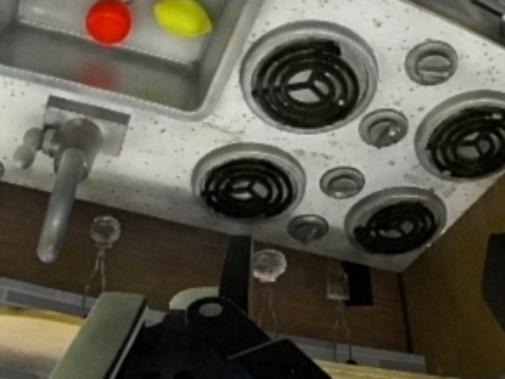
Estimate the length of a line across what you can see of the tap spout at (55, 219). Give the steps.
Actual size ≈ 9.7 cm
Edges: (44, 261), (76, 148)
Size in pixels = √((76 - 44)² + (261 - 148)²) = 117 px
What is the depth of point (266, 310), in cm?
69.2
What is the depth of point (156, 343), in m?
0.116
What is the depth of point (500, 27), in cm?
53.0
